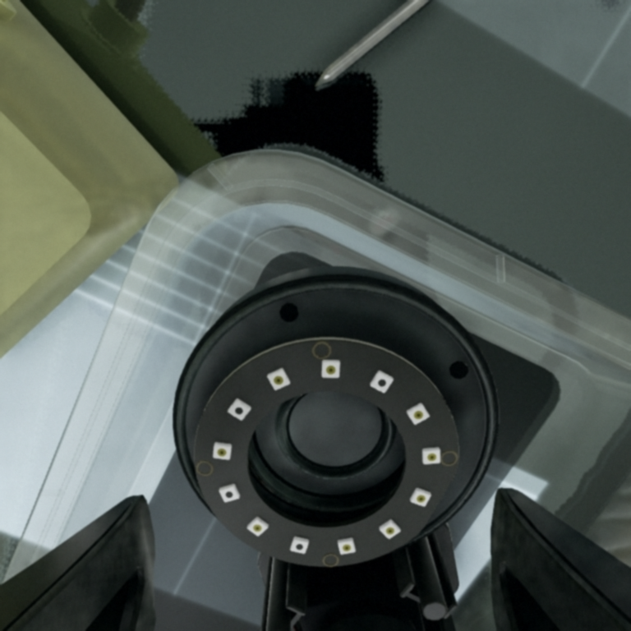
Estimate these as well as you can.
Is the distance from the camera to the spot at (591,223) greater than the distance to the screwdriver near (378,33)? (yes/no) Yes
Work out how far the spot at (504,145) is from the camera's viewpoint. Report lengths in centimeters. I'd estimate 12.0 centimeters.
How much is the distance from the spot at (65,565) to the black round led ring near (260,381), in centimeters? Best guess: 4.7 centimeters.
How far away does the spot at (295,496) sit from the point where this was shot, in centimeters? Its depth is about 12.3 centimeters.
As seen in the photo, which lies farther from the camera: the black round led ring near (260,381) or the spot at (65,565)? The black round led ring near (260,381) is further.
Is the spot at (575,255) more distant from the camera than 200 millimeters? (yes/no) No
